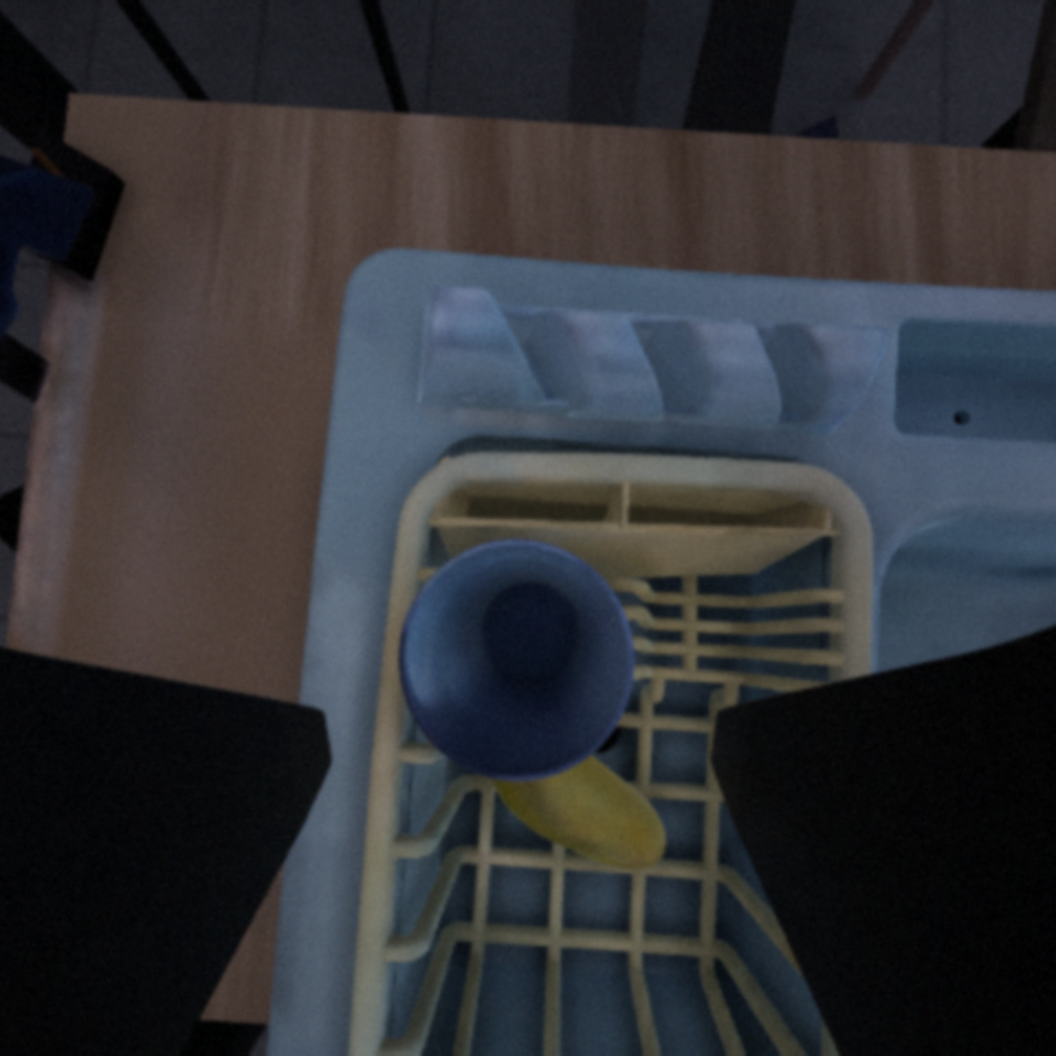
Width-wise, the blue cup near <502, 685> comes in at two inches.
